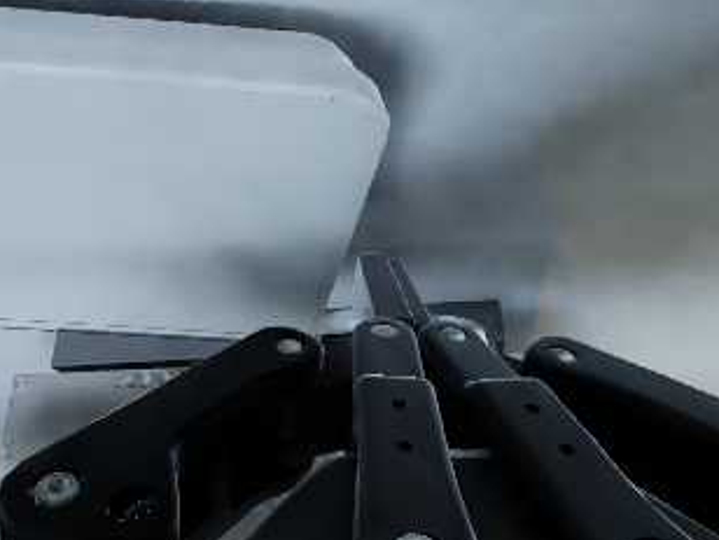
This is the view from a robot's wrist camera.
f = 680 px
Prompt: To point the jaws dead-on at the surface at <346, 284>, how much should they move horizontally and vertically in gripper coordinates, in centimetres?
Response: left: 0.3 cm, down: 1.1 cm

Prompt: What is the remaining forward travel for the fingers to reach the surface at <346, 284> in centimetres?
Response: ~2.8 cm

